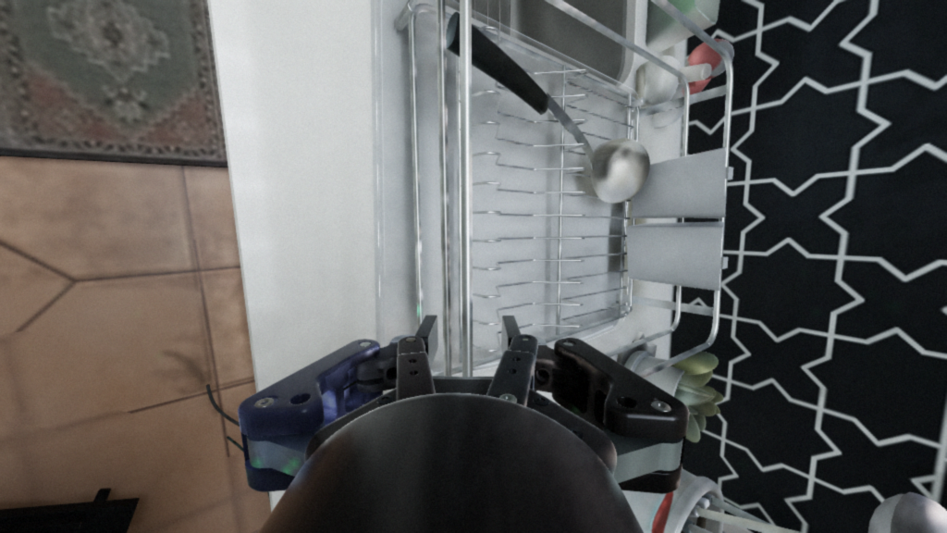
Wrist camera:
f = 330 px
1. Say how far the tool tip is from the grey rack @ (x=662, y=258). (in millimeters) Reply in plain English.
Straight-line range from the fingertips to the grey rack @ (x=662, y=258): 324 millimeters.
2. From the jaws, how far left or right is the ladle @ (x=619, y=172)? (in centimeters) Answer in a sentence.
The lateral move that lines the hand up with the ladle @ (x=619, y=172) is 16.8 centimeters to the right.
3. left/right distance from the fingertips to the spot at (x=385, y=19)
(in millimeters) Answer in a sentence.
Measured left/right from the fingertips, the spot at (x=385, y=19) sits 71 millimeters to the left.
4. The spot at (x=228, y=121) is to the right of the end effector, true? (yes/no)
no
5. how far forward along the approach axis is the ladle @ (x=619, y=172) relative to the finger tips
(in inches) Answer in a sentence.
Looking down the gripper's axis, the fingertips are behind the ladle @ (x=619, y=172) by 8.0 inches.
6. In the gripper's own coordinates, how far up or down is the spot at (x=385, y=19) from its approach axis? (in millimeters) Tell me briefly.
You'd move 223 millimeters up.
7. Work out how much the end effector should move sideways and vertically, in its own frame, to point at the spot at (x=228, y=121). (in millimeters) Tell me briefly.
Shift 162 millimeters to the left and 128 millimeters up.
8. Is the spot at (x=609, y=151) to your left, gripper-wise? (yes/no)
no
